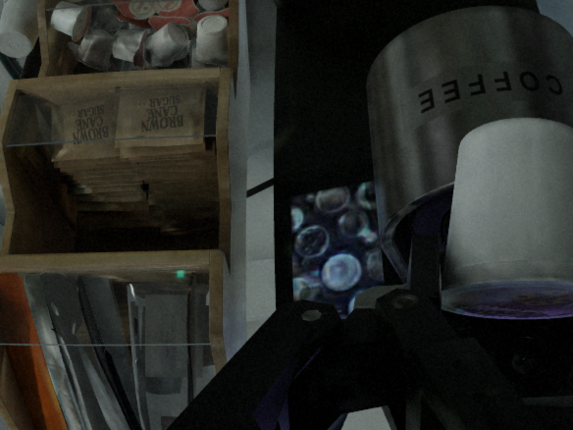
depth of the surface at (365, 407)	12.1 cm
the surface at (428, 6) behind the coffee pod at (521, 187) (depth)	29.1 cm
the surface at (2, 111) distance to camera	40.3 cm
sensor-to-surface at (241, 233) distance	50.2 cm
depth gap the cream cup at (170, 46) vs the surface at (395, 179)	22.9 cm
